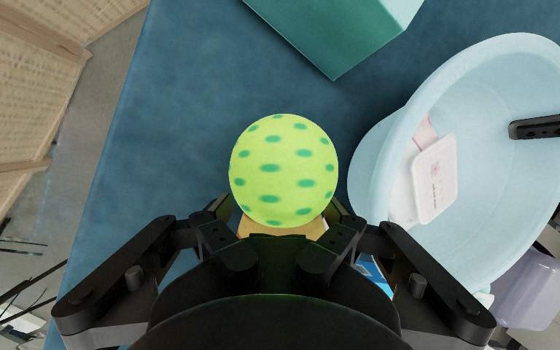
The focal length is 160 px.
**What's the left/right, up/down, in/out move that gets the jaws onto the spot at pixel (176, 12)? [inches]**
4 to the left, then 7 up, then 1 forward

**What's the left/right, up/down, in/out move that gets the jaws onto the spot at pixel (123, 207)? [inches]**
6 to the left, then 0 down, then 1 forward

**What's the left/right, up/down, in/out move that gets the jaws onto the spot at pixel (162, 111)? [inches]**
5 to the left, then 3 up, then 1 forward

